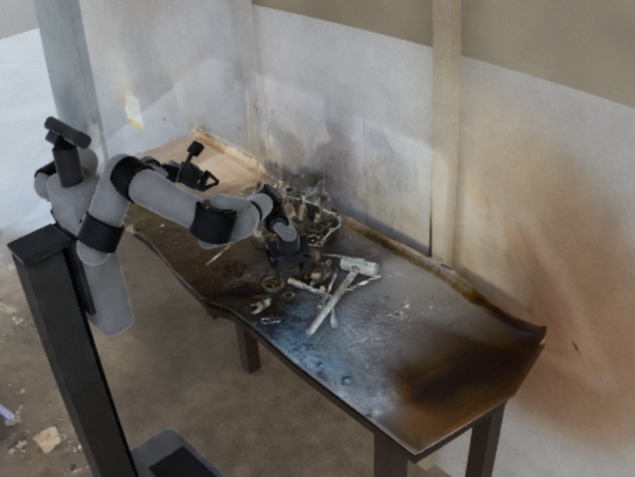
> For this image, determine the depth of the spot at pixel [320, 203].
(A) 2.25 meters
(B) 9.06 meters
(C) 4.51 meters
A
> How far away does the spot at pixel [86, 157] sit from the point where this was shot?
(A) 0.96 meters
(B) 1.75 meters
B
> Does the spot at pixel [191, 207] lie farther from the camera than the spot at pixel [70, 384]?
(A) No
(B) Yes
A
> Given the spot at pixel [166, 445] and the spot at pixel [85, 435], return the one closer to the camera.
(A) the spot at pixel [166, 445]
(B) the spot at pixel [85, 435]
B
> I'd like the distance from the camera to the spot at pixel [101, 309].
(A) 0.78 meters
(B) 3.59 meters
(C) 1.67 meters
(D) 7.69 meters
C
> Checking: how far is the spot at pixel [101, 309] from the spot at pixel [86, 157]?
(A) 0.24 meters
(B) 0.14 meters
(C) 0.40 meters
C
